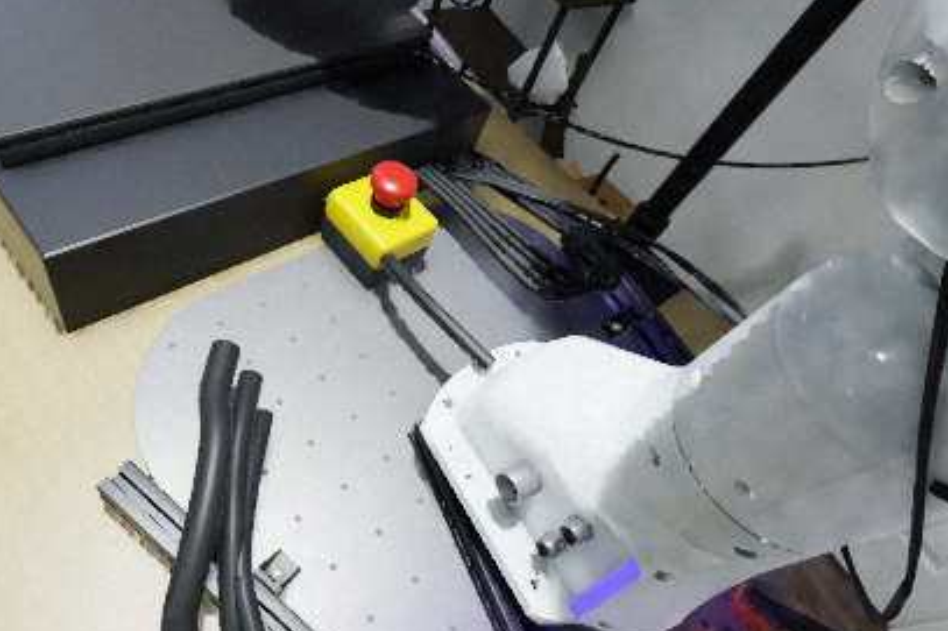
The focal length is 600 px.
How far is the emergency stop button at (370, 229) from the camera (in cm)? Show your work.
True span ≈ 8.7 cm
Edges: (331, 249), (421, 204)
Span in pixels = √((421 - 331)² + (249 - 204)²) = 101 px
Depth = focal length · true span / span in pixels = 600 · 8.7 / 101 = 51.7 cm
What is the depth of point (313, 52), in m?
0.500
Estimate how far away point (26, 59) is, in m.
0.409
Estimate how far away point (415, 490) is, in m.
0.443
